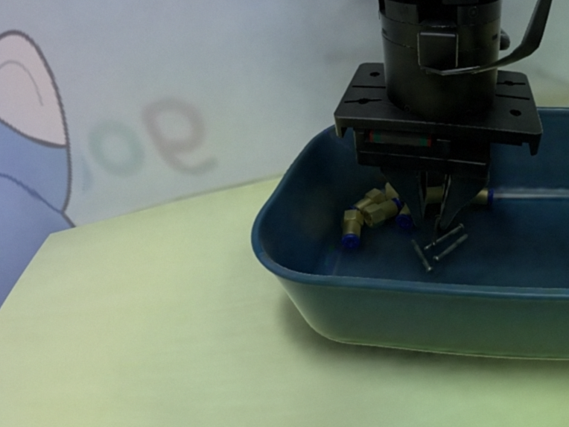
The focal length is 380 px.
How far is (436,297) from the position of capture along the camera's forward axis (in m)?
0.129

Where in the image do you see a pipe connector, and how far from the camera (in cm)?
(374, 215), 25.7 cm

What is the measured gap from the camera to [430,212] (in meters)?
0.260

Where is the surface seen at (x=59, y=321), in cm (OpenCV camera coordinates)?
(-19.7, 9.4, 27.8)

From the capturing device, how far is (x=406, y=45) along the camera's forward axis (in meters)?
0.140

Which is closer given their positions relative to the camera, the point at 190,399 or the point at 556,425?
the point at 556,425

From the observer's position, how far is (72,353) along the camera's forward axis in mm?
243

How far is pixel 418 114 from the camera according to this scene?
16.0 cm

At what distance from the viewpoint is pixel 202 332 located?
231mm

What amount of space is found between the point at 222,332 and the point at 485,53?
21.1 centimetres

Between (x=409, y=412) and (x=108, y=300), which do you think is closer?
(x=409, y=412)

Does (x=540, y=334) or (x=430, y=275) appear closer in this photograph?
(x=540, y=334)

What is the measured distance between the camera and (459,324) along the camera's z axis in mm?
138

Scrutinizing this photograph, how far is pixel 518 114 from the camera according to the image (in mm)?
150

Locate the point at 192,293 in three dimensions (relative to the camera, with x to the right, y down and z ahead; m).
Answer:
(-0.068, 0.058, 0.266)

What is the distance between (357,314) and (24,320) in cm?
31.6

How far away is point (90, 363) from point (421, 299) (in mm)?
227

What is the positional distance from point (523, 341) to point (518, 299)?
0.132 ft
